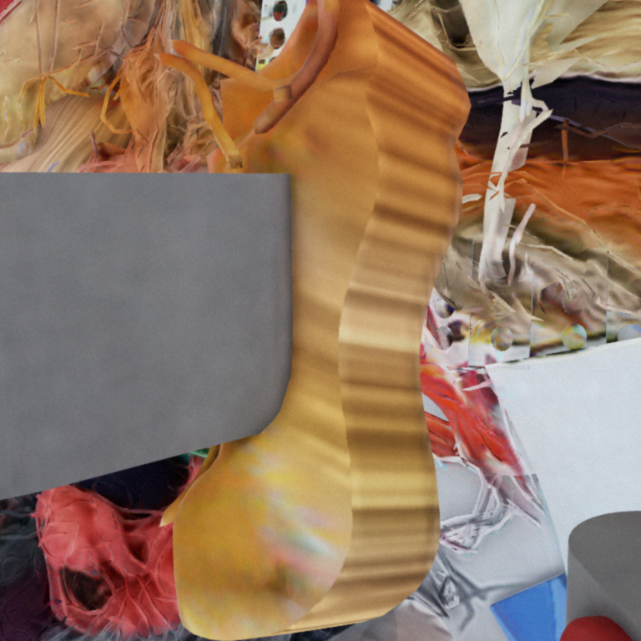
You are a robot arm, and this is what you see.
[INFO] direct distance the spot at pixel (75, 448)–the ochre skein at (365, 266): 4 cm
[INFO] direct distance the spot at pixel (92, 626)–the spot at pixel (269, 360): 44 cm
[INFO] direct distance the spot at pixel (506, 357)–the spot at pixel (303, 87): 23 cm
